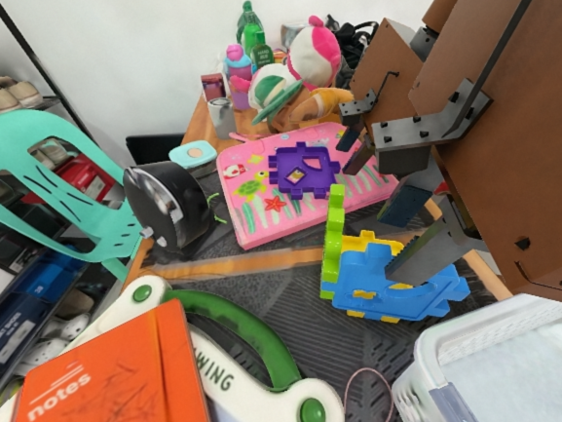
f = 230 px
How far into the scene is the purple plastic toy near (316, 185), counting from the camera (meters)? Digits only.

0.378

Checking: how far is the yellow plastic toy near (365, 278) from the teal plastic chair near (21, 126) (meters)? Digits only.

1.029

Out of the dark red box near (216, 88) and the black rounded appliance near (154, 206), which is closer in?

black rounded appliance

